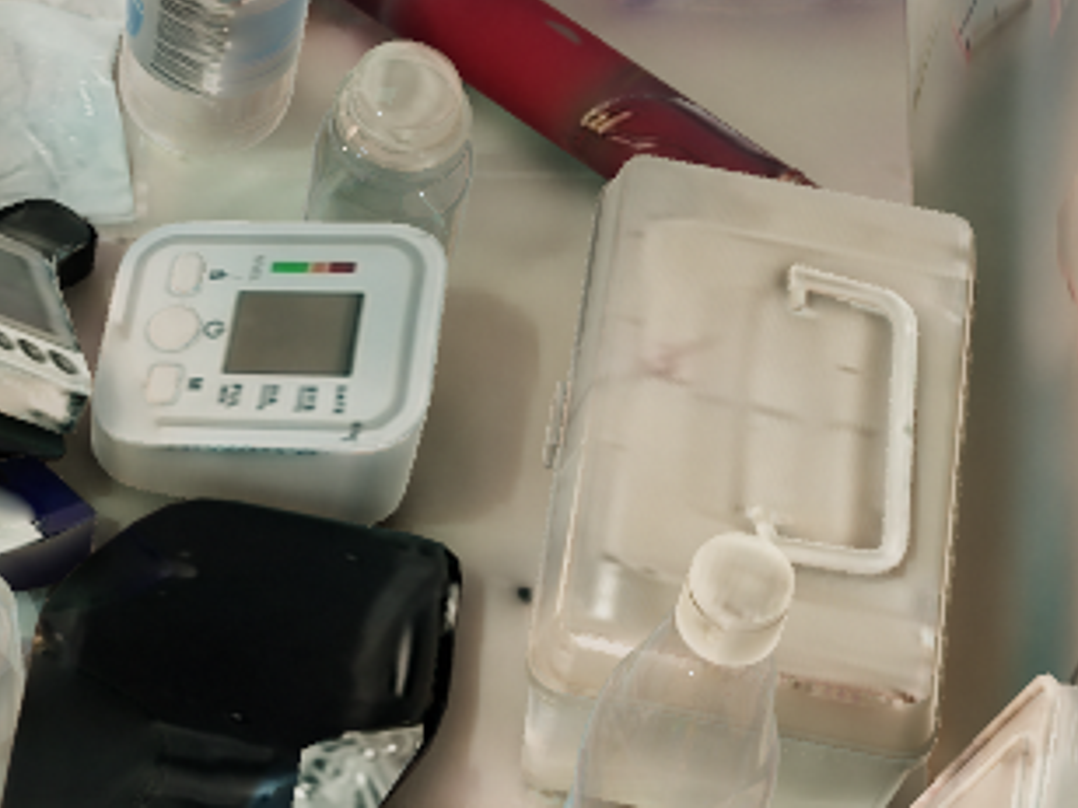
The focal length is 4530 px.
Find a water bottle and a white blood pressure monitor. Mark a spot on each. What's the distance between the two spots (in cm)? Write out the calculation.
Water bottle: pixel (239, 71), depth ≈ 170.3 cm
White blood pressure monitor: pixel (327, 407), depth ≈ 162.2 cm
Difference across the image ≈ 12.2 cm
Depth difference = 170.3 − 162.2 = 8.1 cm
Straight-line distance = √(difference across the image² + depth difference²) = √(12.2² + 8.1²) = 14.6 cm
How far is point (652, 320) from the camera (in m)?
1.589
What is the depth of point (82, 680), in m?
1.585
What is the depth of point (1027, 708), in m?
1.436
